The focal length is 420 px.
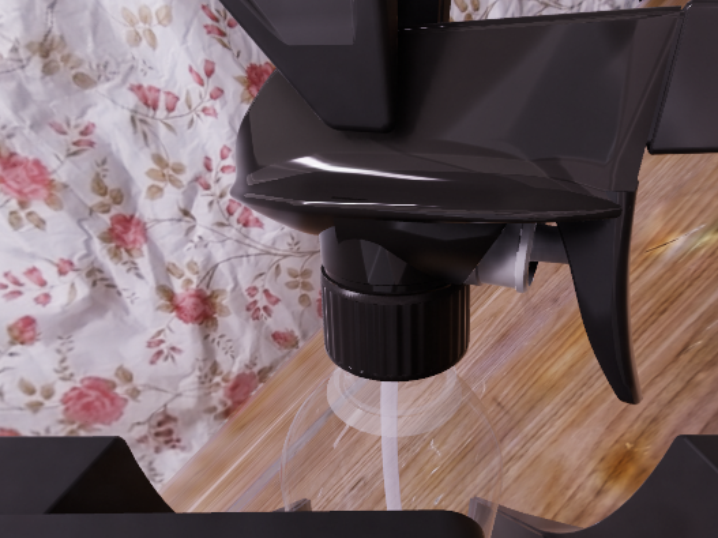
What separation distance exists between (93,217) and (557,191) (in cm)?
67.1

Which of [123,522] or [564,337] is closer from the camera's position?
[123,522]

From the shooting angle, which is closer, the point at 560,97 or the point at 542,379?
the point at 560,97

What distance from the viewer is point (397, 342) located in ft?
0.247

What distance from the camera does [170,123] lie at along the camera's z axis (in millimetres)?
644

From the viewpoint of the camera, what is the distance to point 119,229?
0.632 meters

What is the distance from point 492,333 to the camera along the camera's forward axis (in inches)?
13.59

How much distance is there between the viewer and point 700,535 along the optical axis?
0.126ft

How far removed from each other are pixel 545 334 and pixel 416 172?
10.73 inches

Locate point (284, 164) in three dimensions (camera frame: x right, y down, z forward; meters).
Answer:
(-0.012, -0.017, 0.081)

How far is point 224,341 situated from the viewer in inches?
26.92

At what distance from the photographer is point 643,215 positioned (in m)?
0.312

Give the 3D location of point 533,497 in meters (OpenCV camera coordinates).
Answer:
(0.100, 0.130, 0.204)

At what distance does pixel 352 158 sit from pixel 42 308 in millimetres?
675

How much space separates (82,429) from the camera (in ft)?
2.158

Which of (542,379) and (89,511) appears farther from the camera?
(542,379)

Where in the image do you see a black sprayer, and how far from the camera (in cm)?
(402,300), 7.3 cm

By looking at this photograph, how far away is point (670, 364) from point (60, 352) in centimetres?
71.0
